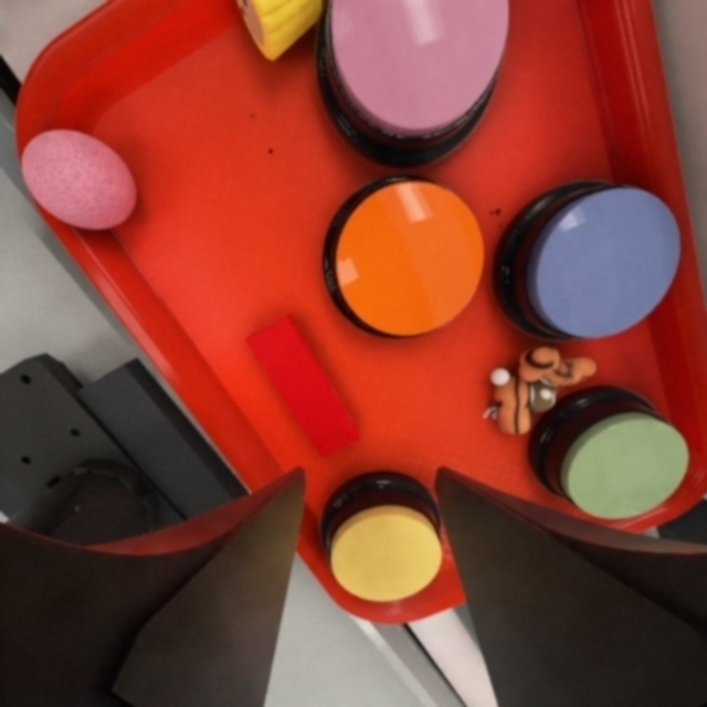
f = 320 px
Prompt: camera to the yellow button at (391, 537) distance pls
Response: 19.4 centimeters

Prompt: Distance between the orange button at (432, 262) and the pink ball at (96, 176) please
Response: 15.1 centimeters

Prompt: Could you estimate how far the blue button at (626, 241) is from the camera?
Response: 14.8 centimeters

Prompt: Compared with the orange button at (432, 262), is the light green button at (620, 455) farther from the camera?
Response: yes

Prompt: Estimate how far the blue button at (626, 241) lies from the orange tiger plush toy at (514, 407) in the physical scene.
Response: 10.0 centimeters

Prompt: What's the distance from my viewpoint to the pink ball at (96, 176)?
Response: 13.8 centimeters

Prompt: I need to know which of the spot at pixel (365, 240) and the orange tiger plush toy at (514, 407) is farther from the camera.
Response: the orange tiger plush toy at (514, 407)

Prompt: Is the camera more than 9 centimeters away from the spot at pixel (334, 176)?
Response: yes

